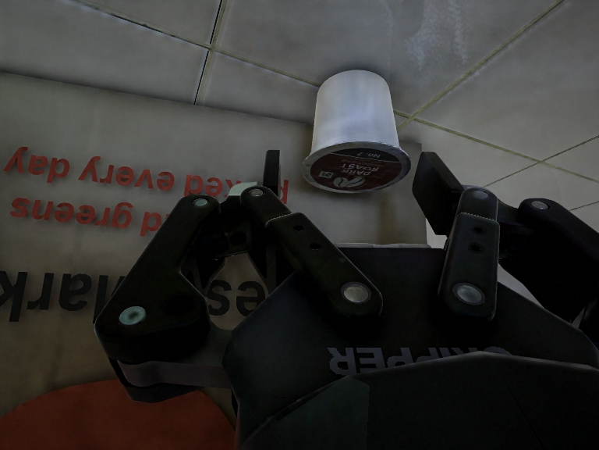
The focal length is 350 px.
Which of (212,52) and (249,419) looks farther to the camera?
(212,52)

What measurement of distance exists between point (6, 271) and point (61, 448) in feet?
0.254

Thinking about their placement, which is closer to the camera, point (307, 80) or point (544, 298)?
point (544, 298)

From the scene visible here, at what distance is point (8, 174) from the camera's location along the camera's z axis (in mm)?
159

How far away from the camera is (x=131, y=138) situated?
176mm

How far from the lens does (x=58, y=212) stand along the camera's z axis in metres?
0.160

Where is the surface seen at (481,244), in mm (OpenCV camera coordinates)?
(49, 5, 93)

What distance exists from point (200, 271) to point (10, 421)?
0.105 m

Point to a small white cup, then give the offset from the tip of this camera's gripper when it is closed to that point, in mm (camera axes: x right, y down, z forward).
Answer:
[341, 137], offset (-5, -7, -24)

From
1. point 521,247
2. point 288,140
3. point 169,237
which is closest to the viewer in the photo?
point 169,237

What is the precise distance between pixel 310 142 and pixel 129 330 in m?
0.149

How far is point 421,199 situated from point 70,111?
0.175 metres

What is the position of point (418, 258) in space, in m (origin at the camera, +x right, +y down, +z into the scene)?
(0.034, 0.010, 0.098)

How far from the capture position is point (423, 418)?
40 millimetres

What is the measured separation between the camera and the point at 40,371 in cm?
14.7

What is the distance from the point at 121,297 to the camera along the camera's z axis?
81 millimetres

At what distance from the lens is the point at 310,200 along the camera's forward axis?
0.189m

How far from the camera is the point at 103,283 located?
158 millimetres
